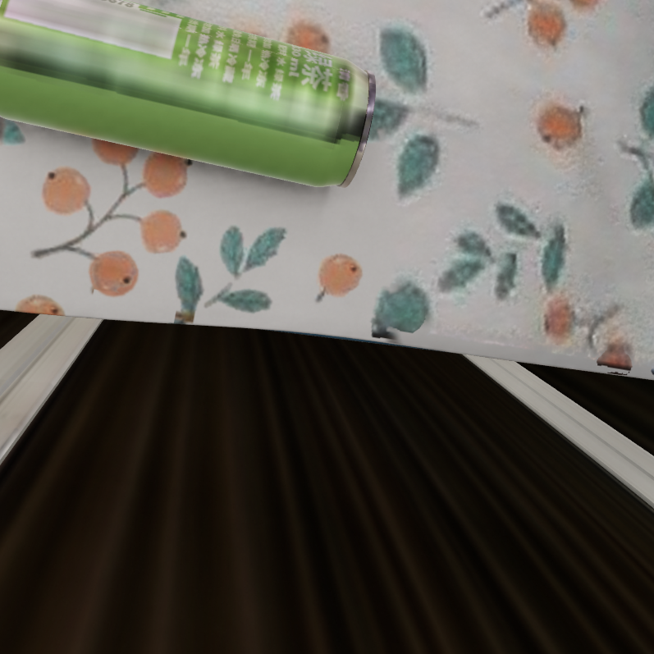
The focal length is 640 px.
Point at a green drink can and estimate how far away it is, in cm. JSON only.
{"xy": [91, 53], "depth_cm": 23.6}
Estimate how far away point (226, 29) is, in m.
0.259
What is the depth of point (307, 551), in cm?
31.1
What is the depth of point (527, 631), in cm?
30.4
